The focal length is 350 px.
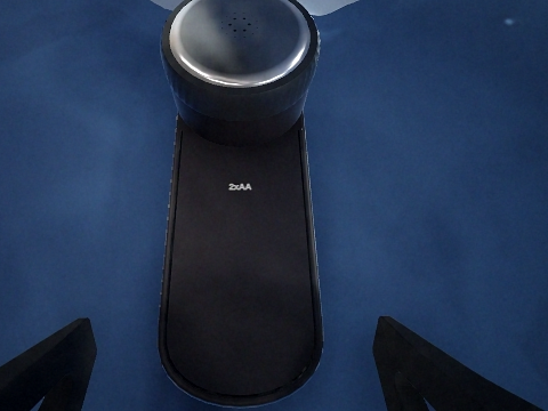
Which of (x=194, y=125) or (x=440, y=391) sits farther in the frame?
(x=194, y=125)

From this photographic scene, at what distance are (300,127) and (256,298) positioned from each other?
71 mm

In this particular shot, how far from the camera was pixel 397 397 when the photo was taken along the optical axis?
93 mm

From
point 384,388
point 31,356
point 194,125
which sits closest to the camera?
point 31,356

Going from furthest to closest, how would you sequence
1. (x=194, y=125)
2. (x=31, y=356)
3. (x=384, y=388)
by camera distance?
(x=194, y=125) → (x=384, y=388) → (x=31, y=356)

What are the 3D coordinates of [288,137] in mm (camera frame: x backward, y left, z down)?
(-143, -6, -28)

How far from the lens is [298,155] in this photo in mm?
140

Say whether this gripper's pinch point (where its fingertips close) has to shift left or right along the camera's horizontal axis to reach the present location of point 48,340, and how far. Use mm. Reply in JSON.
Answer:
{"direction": "left", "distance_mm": 43}

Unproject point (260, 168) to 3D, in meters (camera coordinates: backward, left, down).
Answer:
(-0.136, 0.005, -0.014)

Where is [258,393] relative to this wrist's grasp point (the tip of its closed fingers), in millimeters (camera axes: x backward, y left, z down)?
(-1, -7, 18)

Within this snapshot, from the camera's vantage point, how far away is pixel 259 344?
0.11 metres

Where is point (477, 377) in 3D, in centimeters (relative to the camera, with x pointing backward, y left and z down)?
(-7.2, -4.0, 3.4)

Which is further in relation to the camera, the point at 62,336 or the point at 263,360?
the point at 263,360

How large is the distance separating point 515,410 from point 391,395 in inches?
1.52

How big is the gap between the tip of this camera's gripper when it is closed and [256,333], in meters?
0.01

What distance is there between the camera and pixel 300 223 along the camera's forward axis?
128 millimetres

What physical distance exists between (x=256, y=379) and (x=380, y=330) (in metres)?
0.04

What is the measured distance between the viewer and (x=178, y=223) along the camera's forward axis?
0.12 meters

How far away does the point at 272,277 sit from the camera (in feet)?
0.39

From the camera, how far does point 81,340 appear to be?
92 mm

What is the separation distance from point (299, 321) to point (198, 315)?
33 millimetres

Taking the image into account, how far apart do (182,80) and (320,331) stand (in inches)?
3.66

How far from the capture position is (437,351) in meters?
0.08

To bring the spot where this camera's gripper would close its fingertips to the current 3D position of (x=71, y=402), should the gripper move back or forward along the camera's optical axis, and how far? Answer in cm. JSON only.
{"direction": "back", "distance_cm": 1.7}

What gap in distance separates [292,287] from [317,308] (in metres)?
0.01

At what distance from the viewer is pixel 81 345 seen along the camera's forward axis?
0.09 metres
